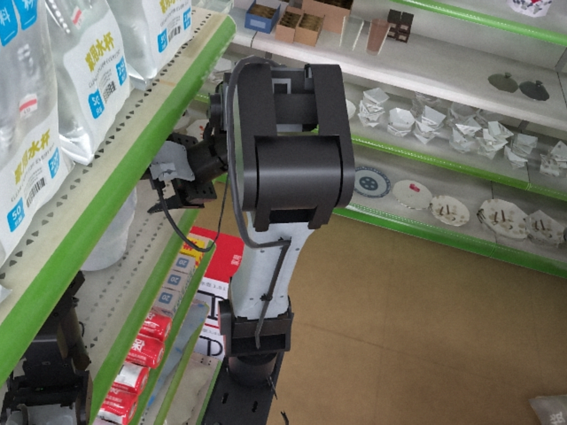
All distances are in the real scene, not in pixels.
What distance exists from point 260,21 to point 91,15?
1.501 metres

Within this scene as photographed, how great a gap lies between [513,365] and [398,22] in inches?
54.64

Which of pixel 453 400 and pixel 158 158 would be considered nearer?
pixel 158 158

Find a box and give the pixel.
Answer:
[184,264]

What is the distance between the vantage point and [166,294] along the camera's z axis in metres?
1.035

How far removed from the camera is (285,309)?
59.1cm

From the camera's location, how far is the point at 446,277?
218.5 centimetres

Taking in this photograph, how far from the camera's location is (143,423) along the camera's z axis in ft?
3.817

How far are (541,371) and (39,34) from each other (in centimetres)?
207.7

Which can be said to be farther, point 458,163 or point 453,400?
point 458,163

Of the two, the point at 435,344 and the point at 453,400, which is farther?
the point at 435,344

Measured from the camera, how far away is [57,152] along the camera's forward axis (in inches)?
18.65

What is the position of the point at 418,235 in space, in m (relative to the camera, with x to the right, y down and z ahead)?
(0.595, 0.099, 2.258)

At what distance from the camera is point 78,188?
0.514m

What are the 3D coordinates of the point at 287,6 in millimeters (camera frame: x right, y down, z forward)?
(16, -798, 1986)

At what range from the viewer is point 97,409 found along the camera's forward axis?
0.665m

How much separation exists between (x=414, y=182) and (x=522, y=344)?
825mm

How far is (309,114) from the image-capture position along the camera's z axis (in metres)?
0.447
